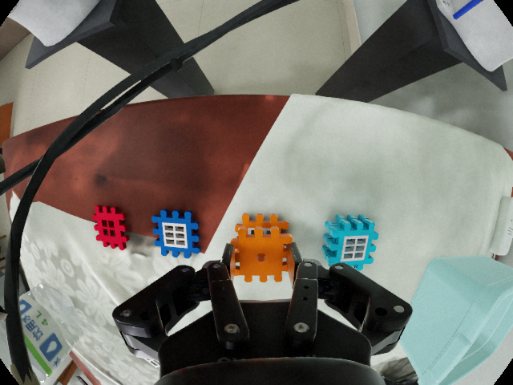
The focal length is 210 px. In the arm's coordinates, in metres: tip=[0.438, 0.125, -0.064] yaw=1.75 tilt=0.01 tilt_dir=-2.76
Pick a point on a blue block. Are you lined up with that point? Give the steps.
Blue block: at (163, 232)
Where the gripper would land: (260, 240)
Offset right in the picture: about -0.094 m
Offset up in the picture: about 0.008 m
Picture right, in the arm's axes = (cos(yaw), sin(yaw)) = (cos(1.75), sin(1.75)) = (-0.178, 0.984)
Picture up, in the arm's axes = (-sin(yaw), cos(yaw)) = (-0.984, -0.178)
Move = offset right * picture right + offset up * picture up = -0.094 * (-0.178, 0.984) + 0.008 * (-0.984, -0.178) = (0.009, -0.094) m
Goal = tip + move = (0.438, 0.125) + (0.009, -0.094) = (0.447, 0.031) m
Distance to move = sqrt(0.009^2 + (-0.094)^2) = 0.094 m
Lined up (within 0.02 m)? 0.094 >= 0.02, so no
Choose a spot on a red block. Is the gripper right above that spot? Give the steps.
Red block: at (119, 239)
Where the gripper would land: (260, 240)
Offset right in the picture: about -0.150 m
Offset up in the picture: about -0.004 m
Picture right, in the arm's axes = (cos(yaw), sin(yaw)) = (cos(1.75), sin(1.75)) = (-0.178, 0.984)
Picture up, in the arm's axes = (-sin(yaw), cos(yaw)) = (-0.984, -0.178)
Move = offset right * picture right + offset up * picture up = -0.150 * (-0.178, 0.984) + (-0.004) * (-0.984, -0.178) = (0.031, -0.147) m
Goal = tip + move = (0.438, 0.125) + (0.031, -0.147) = (0.469, -0.022) m
Distance to move = sqrt(0.031^2 + (-0.147)^2) = 0.150 m
Lined up (within 0.02 m)? 0.150 >= 0.02, so no
